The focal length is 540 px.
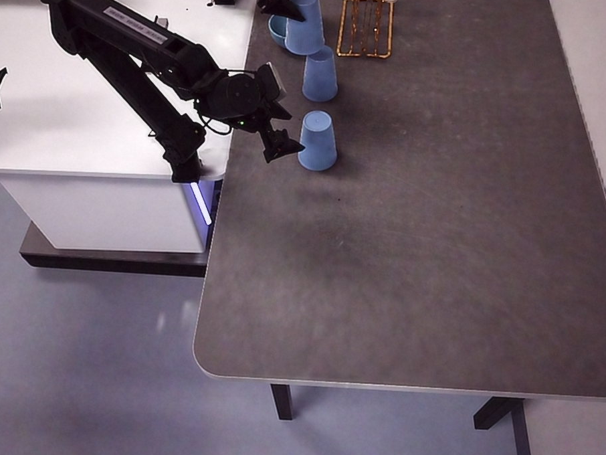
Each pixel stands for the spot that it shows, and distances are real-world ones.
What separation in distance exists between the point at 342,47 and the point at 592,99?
588 millimetres

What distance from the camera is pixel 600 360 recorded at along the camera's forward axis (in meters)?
0.911

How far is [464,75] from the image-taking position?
1290mm

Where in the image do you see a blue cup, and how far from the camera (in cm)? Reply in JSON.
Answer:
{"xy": [301, 35], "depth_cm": 107.9}

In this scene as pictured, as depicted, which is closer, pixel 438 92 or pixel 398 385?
pixel 398 385

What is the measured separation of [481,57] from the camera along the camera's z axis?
1322 mm

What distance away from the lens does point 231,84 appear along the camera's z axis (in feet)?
2.621

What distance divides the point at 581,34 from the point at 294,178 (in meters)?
0.751

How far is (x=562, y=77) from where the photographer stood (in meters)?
1.272

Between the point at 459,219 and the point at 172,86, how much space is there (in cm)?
60.0

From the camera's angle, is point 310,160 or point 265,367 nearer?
point 265,367

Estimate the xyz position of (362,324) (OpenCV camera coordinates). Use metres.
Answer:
(0.106, 0.171, 0.959)

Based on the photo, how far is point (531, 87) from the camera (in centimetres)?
126.0

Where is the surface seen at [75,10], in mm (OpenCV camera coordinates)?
(-366, -350, 862)

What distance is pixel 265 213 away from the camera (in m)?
1.092

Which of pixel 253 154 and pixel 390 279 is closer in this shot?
pixel 390 279

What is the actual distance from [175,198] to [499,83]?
34.56 inches

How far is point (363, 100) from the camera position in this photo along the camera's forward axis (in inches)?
49.39
